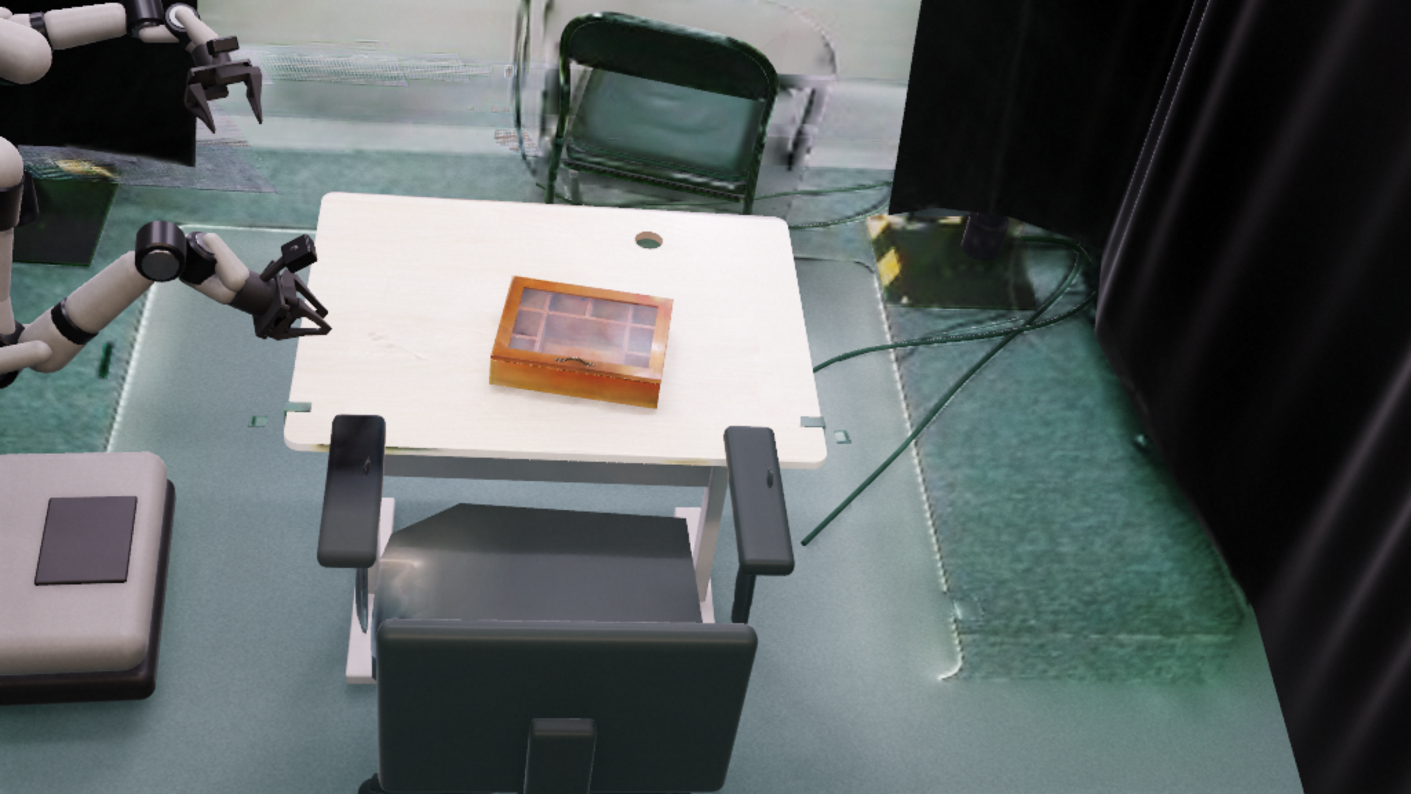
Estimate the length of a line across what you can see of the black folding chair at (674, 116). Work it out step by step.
True size ≈ 42.8 cm
Edge pixels: (559, 105), (770, 126)
Size in the image = √((770 − 559)² + (126 − 105)²) = 212 px
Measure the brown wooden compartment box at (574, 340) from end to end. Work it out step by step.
True size ≈ 25.8 cm
Edge pixels: (497, 329), (665, 354)
Size in the image = √((665 − 497)² + (354 − 329)²) = 170 px
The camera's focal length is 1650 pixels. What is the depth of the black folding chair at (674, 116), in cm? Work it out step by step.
Distance = focal length × true size / size in the image = 1650 × 42.8 / 212 = 333.1 cm
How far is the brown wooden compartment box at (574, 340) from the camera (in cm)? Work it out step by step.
Distance = focal length × true size / size in the image = 1650 × 25.8 / 170 = 250.4 cm
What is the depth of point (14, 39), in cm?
237.3
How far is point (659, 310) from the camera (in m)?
2.587
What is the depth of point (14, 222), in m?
2.147
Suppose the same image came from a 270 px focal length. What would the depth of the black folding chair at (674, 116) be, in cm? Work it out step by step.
Distance = focal length × true size / size in the image = 270 × 42.8 / 212 = 54.5 cm
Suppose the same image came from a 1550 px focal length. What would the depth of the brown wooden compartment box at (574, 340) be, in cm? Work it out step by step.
Distance = focal length × true size / size in the image = 1550 × 25.8 / 170 = 235.2 cm
